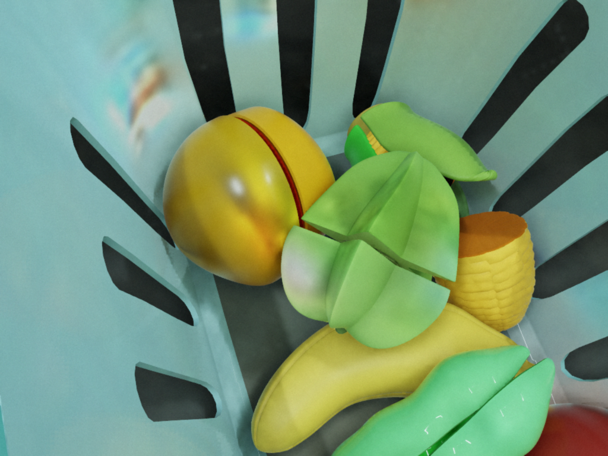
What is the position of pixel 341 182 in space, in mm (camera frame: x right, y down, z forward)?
(12, -14, 179)

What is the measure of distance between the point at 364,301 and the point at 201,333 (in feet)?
0.22

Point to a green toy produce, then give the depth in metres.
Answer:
(414, 212), 0.170 metres

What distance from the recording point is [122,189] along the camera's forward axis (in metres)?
0.23

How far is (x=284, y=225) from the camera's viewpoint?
0.570 ft

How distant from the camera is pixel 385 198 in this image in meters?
0.16

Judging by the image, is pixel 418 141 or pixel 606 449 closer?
pixel 606 449

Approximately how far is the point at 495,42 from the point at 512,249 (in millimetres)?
73

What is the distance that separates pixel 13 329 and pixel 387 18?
23.8cm

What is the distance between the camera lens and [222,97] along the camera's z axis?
0.825 feet

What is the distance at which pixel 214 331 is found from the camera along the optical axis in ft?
0.68

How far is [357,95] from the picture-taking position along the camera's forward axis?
0.26 meters

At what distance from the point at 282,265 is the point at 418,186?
1.88 inches

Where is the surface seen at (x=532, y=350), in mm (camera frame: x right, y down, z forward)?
(85, 46, 212)

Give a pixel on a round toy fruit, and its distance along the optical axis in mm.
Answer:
(211, 181), 171 mm

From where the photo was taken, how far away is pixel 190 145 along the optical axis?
0.595ft

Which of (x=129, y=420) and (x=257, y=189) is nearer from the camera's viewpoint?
(x=129, y=420)

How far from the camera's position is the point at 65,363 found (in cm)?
9.9
